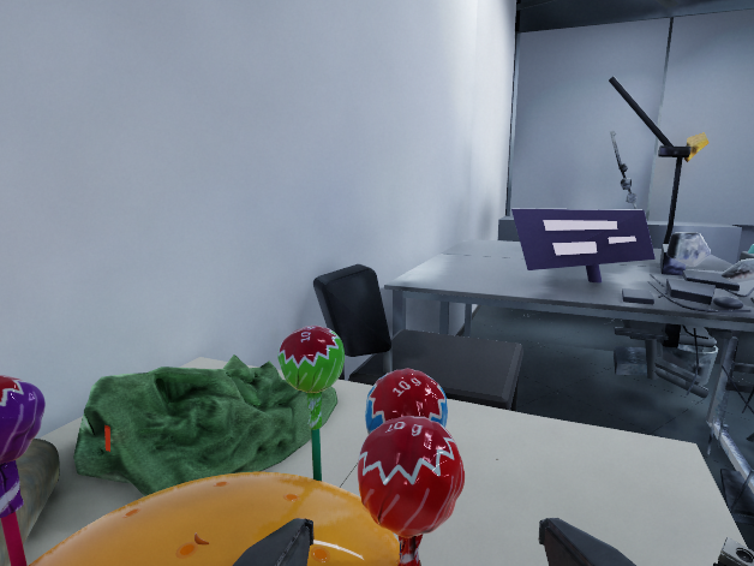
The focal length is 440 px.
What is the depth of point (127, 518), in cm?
15.1
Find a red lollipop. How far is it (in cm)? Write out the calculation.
Pixel: (420, 459)
Edge pixels: (358, 490), (461, 490)
Size in pixels = 461 − 358 = 103 px
True size ≈ 2.5 cm
Depth = focal length × true size ÷ size in pixels = 440 × 2.5 ÷ 103 = 10.7 cm
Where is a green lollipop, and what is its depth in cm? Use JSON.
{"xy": [315, 345], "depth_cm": 17.2}
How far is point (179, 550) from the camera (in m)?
0.131
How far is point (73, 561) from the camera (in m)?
0.134
